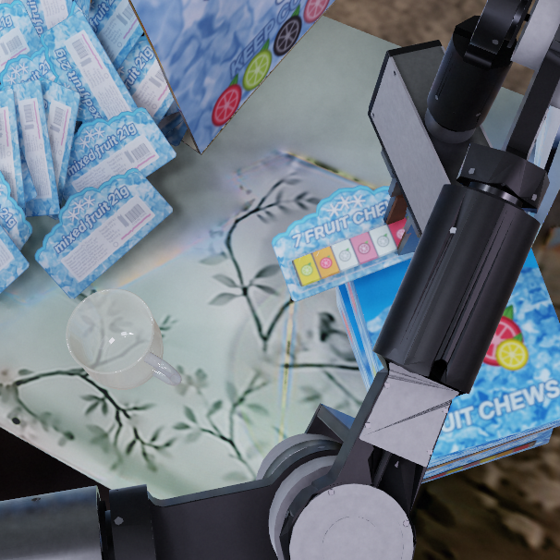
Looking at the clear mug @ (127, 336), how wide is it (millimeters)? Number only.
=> 86
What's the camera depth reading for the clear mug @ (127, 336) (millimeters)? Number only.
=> 1133
